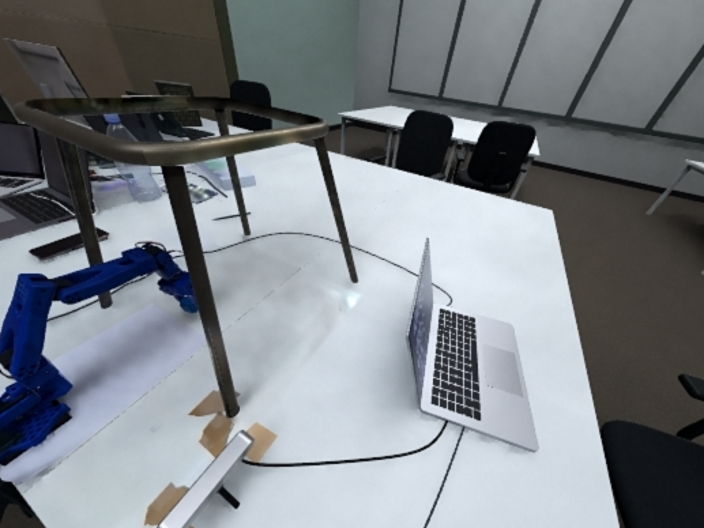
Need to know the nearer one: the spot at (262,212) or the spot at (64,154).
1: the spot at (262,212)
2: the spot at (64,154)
2
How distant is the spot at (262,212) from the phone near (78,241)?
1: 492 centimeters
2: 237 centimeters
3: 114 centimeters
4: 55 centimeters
4
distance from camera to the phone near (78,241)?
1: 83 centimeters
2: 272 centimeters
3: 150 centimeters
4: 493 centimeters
1
